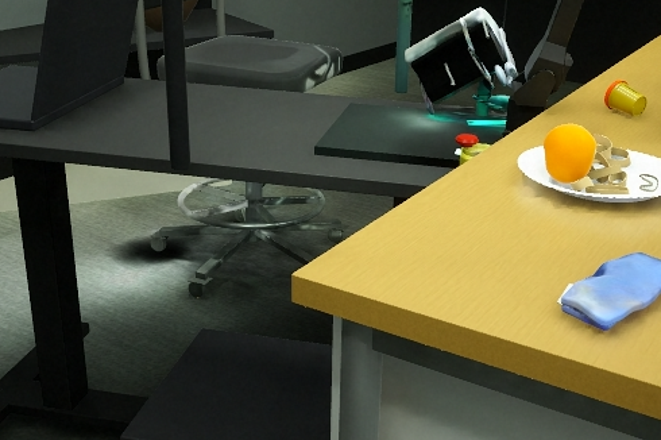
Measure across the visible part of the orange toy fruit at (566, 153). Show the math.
Actual span ≈ 6.3 cm
Edge pixels: (544, 153), (594, 153)
Span in pixels = 594 − 544 = 50 px
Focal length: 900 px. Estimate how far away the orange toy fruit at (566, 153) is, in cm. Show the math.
Distance = focal length × actual span ÷ span in pixels = 900 × 6.3 ÷ 50 = 113.4 cm
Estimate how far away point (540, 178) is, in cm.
115.7
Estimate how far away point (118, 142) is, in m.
1.54
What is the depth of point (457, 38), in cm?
163.8
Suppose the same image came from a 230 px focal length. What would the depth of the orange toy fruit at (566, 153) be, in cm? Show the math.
Distance = focal length × actual span ÷ span in pixels = 230 × 6.3 ÷ 50 = 29.0 cm
